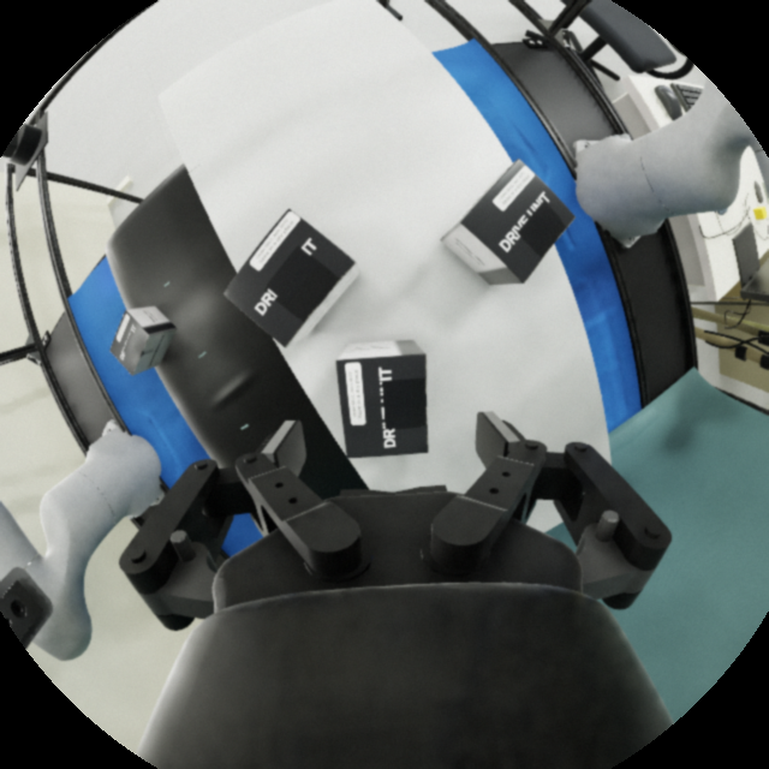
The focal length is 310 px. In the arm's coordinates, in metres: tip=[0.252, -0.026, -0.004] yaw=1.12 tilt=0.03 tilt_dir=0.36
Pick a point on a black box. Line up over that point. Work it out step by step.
Black box: at (389, 371)
Spot straight below the gripper: (388, 419)
Offset right in the picture: about 0.001 m
Offset up in the picture: about 0.027 m
Picture right, in the arm's axes = (cos(yaw), sin(yaw)) = (cos(1.12), sin(1.12)) = (0.436, 0.900)
Picture up, in the arm's axes = (-sin(yaw), cos(yaw)) = (-0.900, 0.436)
Move = offset right * picture right + offset up * picture up = 0.001 * (0.436, 0.900) + 0.027 * (-0.900, 0.436) = (-0.024, 0.013) m
New position = tip + move = (0.252, -0.026) + (-0.024, 0.013) = (0.228, -0.013) m
Length of the move = sqrt((-0.024)^2 + 0.013^2) = 0.027 m
Lined up before the move (within 0.02 m)? 0.027 >= 0.02, so no
